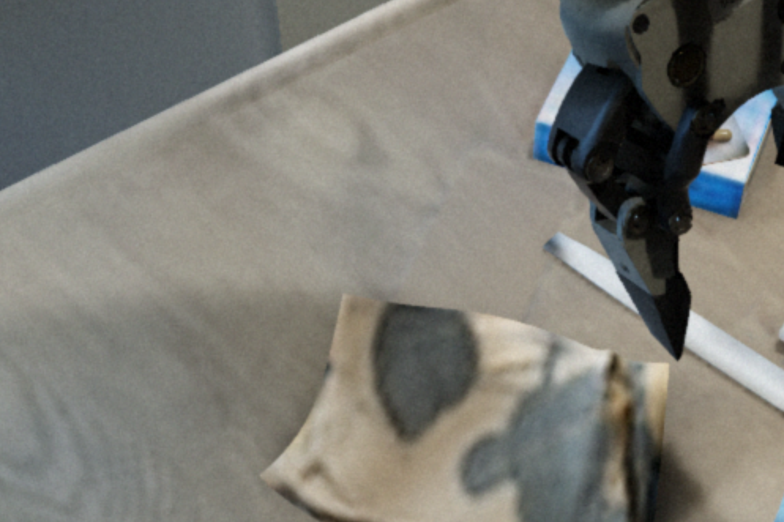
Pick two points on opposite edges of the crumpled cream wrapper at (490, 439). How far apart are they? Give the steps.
True span: about 14.8 cm
Opposite edges: (317, 398), (659, 480)
Span in pixels = sqrt((659 - 317)^2 + (480 - 398)^2) = 352 px
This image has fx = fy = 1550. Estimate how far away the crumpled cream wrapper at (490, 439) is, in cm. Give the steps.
Depth = focal length * true span / span in pixels = 1550 * 14.8 / 352 = 65.2 cm
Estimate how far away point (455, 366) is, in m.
0.66
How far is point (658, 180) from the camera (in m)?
0.45
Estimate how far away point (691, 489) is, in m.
0.66
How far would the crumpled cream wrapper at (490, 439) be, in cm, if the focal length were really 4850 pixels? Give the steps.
Depth = focal length * true span / span in pixels = 4850 * 14.8 / 352 = 203.9 cm
